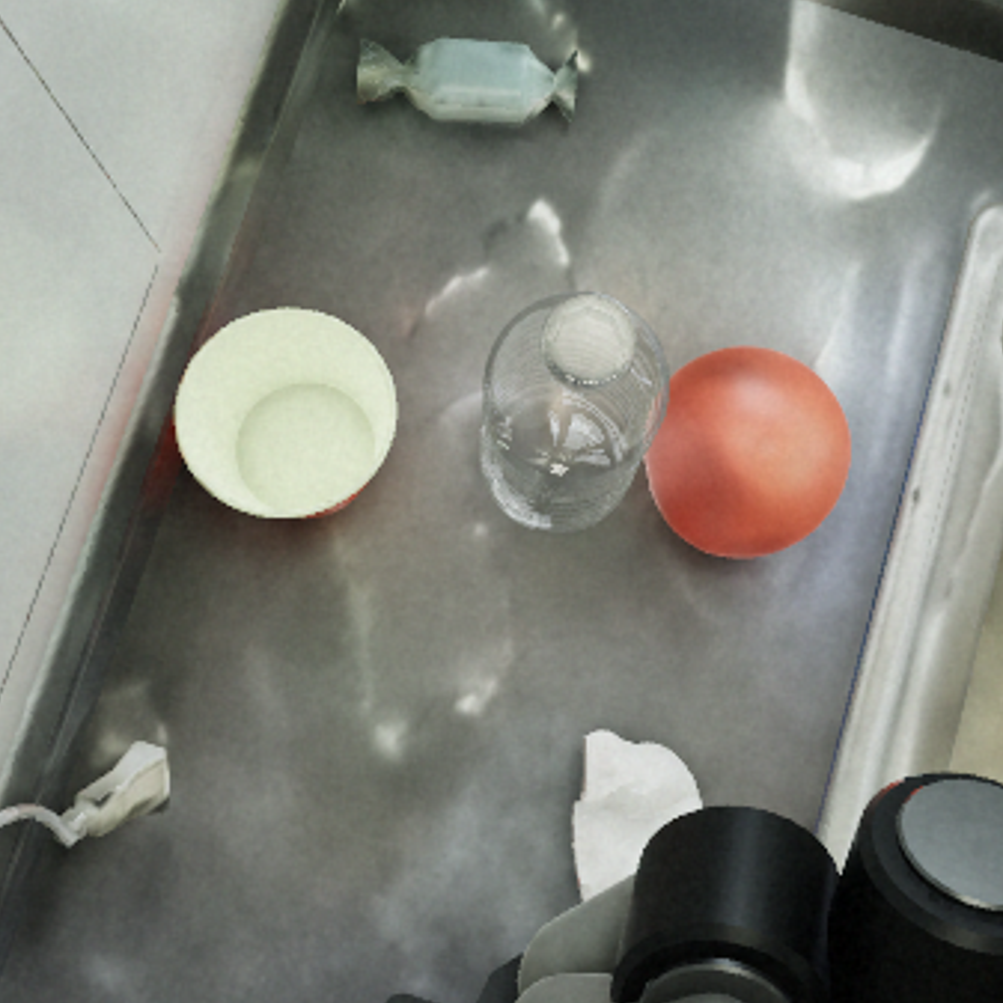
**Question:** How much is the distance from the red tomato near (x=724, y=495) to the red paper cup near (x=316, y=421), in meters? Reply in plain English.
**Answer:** 0.168 m or so.

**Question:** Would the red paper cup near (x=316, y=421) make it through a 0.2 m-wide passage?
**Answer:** yes

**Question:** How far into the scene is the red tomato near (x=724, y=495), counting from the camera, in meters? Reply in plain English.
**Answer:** Its depth is about 0.747 m.

